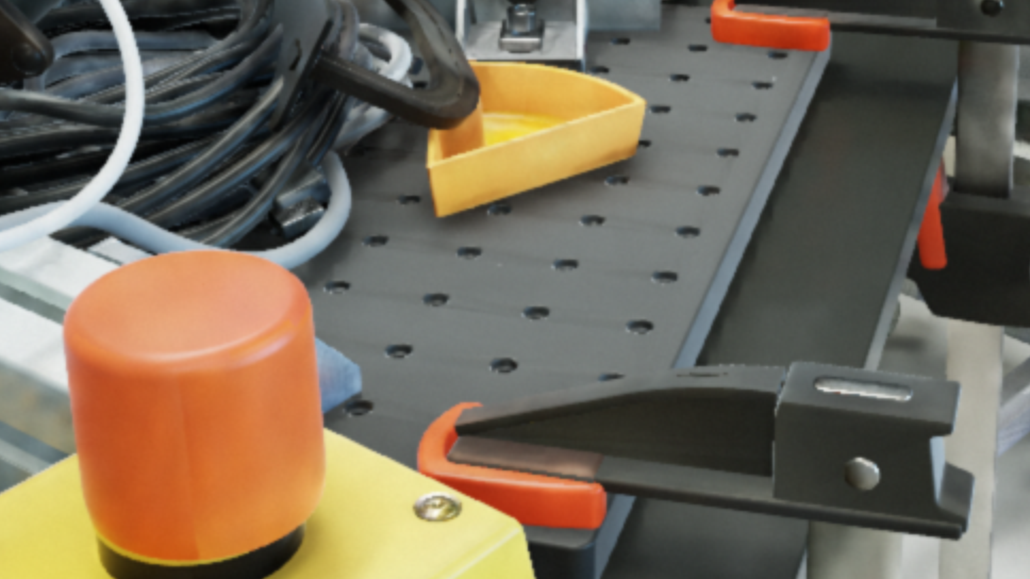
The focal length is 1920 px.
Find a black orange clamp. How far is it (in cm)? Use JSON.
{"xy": [701, 437], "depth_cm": 37.4}
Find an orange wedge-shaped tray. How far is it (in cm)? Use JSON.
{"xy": [518, 105], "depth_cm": 55.4}
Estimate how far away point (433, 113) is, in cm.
50.1
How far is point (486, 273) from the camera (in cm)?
47.6
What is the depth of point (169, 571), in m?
0.286
